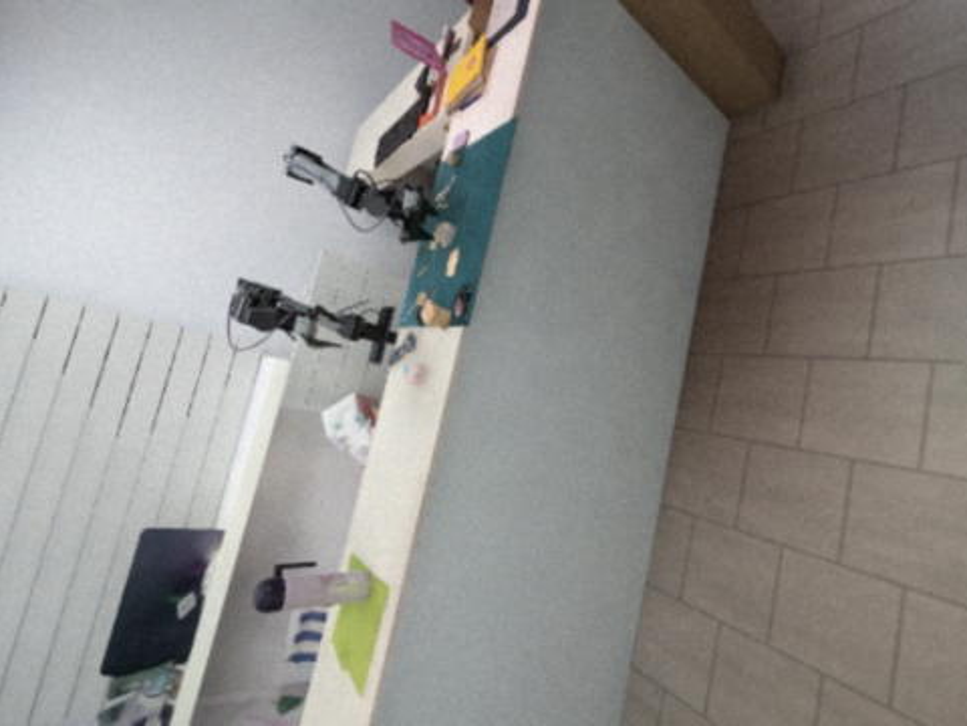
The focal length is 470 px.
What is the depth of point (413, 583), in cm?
122.0
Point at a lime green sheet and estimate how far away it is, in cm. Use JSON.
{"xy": [359, 616], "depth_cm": 131.3}
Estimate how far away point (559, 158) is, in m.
1.447
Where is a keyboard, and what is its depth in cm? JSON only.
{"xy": [389, 146], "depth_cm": 207.5}
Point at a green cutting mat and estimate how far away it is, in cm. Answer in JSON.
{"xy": [486, 172], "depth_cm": 135.6}
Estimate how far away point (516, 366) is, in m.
1.387
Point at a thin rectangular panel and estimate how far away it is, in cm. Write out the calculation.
Position in the image: (401, 35)
Edges: (391, 31), (445, 63)
Size in the image = √((445 - 391)² + (63 - 31)²) = 63 px
Physical size ≈ 21.9 cm
Distance = focal length · physical size / size in the image = 470 · 21.9 / 63 = 163.4 cm
